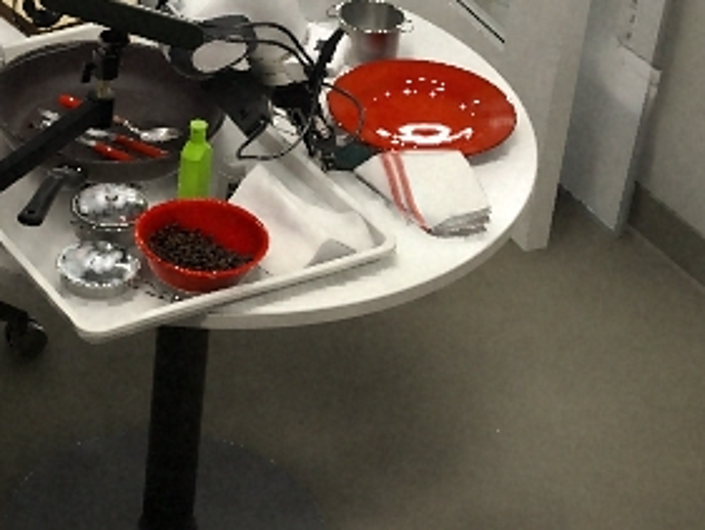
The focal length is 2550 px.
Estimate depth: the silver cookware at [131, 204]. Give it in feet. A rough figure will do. 10 ft
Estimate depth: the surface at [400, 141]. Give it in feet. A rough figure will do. 11 ft
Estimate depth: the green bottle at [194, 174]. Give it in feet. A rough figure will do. 10 ft
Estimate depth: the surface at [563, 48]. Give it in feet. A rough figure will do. 14 ft
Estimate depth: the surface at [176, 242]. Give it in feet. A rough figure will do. 10 ft
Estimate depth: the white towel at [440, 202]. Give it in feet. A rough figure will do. 11 ft
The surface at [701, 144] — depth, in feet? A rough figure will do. 15 ft
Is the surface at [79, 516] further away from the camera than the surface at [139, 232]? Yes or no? yes
